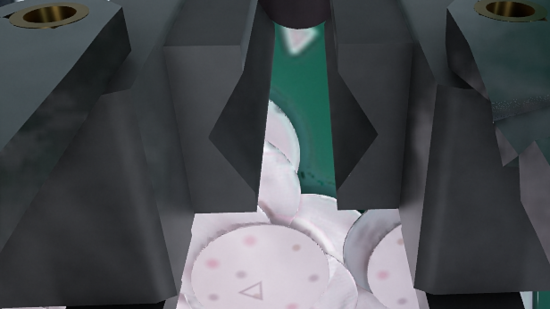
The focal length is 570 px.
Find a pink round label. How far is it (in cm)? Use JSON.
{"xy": [269, 274], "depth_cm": 20.6}
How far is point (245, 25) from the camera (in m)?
0.06
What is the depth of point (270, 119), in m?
0.18
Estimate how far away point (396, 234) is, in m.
0.21
